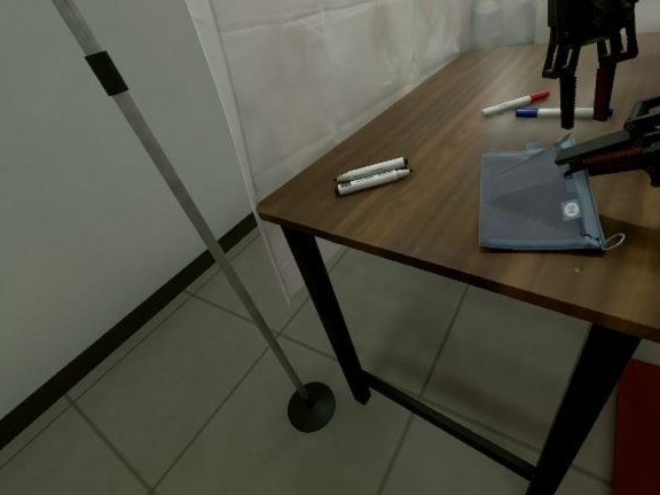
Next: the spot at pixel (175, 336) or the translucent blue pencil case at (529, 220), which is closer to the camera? Of the spot at pixel (175, 336) and the translucent blue pencil case at (529, 220), the lower depth value goes to the translucent blue pencil case at (529, 220).
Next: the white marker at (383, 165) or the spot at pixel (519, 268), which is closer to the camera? Of the white marker at (383, 165) and the spot at pixel (519, 268), the lower depth value goes to the spot at pixel (519, 268).
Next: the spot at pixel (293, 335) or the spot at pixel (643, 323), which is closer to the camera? Of the spot at pixel (293, 335) and the spot at pixel (643, 323), the lower depth value goes to the spot at pixel (643, 323).
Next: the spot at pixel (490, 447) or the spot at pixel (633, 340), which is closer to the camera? Of the spot at pixel (490, 447) and the spot at pixel (633, 340), the lower depth value goes to the spot at pixel (633, 340).
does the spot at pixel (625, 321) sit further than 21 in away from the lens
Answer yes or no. No
